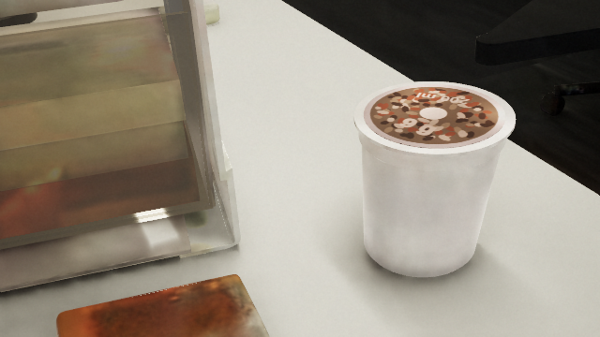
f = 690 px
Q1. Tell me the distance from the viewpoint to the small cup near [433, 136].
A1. Approximately 19.0cm.

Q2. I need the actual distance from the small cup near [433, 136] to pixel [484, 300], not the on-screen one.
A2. Approximately 5.1cm.

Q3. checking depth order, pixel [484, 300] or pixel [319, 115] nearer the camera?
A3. Pixel [484, 300].

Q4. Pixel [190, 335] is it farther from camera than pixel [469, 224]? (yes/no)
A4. No.

